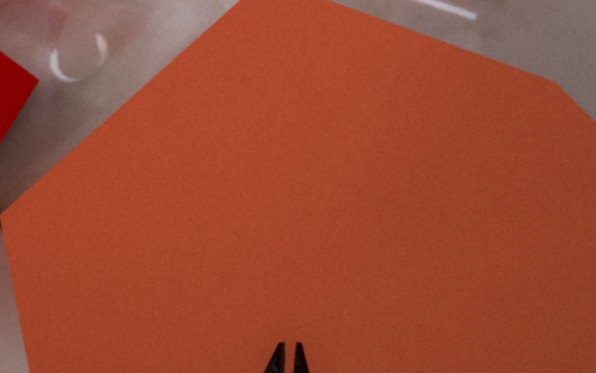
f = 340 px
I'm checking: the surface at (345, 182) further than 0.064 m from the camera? Yes
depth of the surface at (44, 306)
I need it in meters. Depth: 0.148 m.
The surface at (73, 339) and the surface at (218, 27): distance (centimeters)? Approximately 15.9 cm.
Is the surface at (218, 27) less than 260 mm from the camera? Yes
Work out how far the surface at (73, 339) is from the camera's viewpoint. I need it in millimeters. Around 144 mm.
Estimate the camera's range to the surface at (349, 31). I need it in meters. Estimated at 0.180 m.
